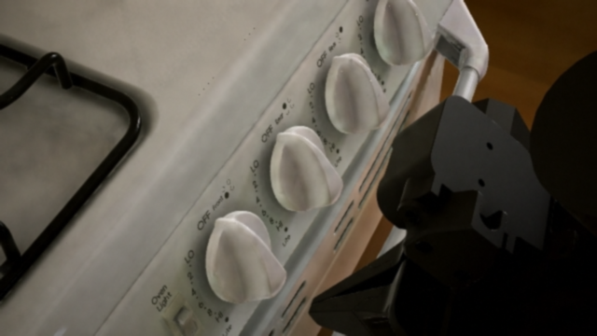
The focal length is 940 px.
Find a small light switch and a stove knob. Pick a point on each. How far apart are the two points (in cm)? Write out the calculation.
Small light switch: at (183, 324), depth ≈ 49.4 cm
Stove knob: at (354, 79), depth ≈ 58.5 cm
Offset in the image plane ≈ 16.7 cm
Depth offset = 58.5 − 49.4 = 9.1 cm
Total distance = √(offset in the image plane² + depth offset²) = √(16.7² + 9.1²) = 19.0 cm
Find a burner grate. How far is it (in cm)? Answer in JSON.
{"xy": [47, 237], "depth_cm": 45.9}
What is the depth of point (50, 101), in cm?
54.2
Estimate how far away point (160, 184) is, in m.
0.487
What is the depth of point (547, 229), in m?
0.354
